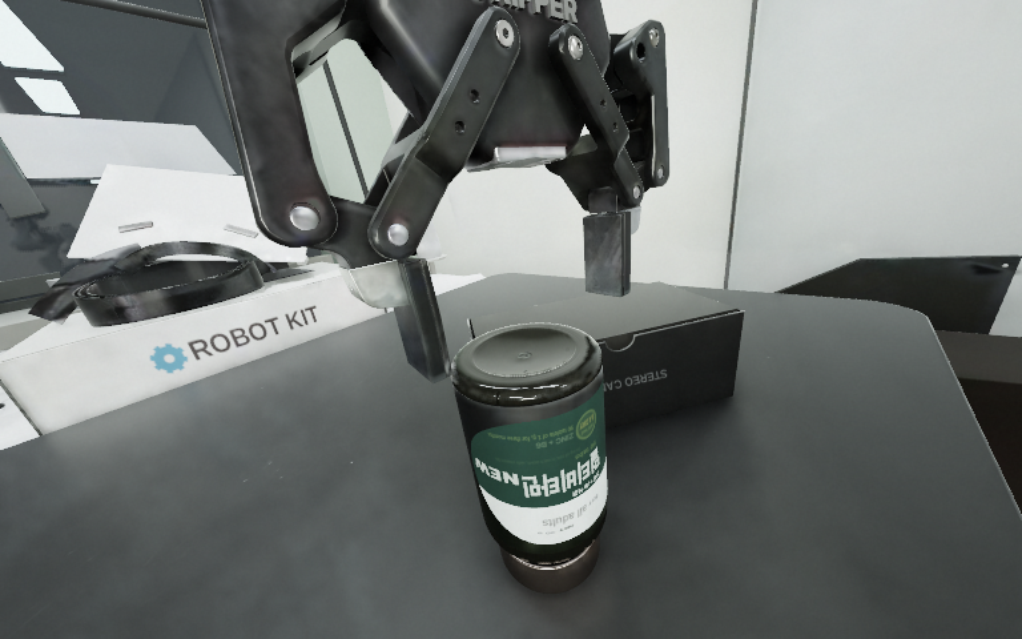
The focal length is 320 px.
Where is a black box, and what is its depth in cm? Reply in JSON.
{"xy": [675, 358], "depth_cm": 23.8}
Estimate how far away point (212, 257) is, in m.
0.561
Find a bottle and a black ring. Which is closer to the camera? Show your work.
Bottle: pixel (560, 454), depth ≈ 11.6 cm
Black ring: pixel (129, 296), depth ≈ 41.6 cm
Depths: 11.6 < 41.6
Answer: bottle
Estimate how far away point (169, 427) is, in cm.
33.6
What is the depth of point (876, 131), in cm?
90.6
